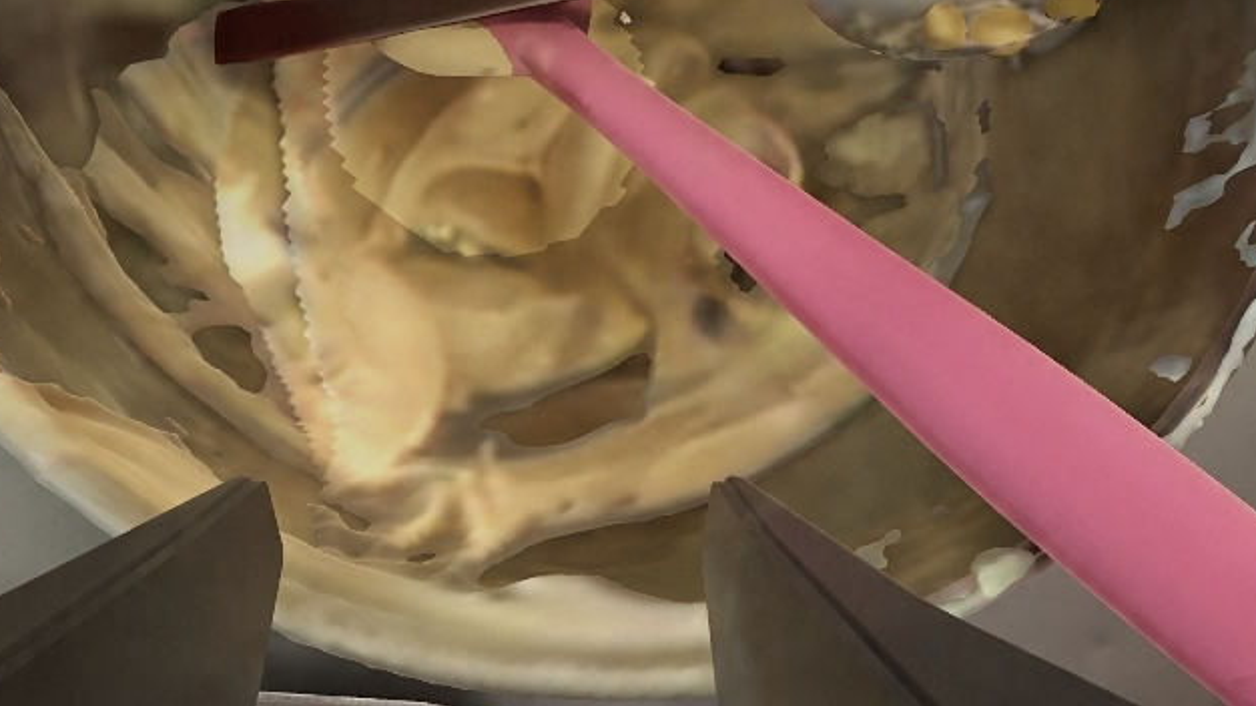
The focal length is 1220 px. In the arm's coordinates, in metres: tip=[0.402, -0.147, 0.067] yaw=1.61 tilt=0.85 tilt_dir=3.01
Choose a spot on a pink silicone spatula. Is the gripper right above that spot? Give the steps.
Pink silicone spatula: at (1080, 490)
Where the gripper would land: (384, 419)
Gap right in the image: about 0.081 m
Gap up in the image: about -0.003 m
Image right, in the arm's axes = (cos(yaw), sin(yaw)) = (cos(1.61), sin(1.61)) = (-0.039, 0.999)
Image up, in the arm's axes = (-sin(yaw), cos(yaw)) = (-0.999, -0.039)
Move = gap right * image right + gap up * image up = 0.081 * (-0.039, 0.999) + (-0.003) * (-0.999, -0.039) = (0.000, 0.081) m
New position = tip + move = (0.402, -0.147) + (0.000, 0.081) = (0.402, -0.066) m
Distance to move = sqrt(0.000^2 + 0.081^2) = 0.081 m
Lined up (within 0.02 m)? 0.081 >= 0.02, so no
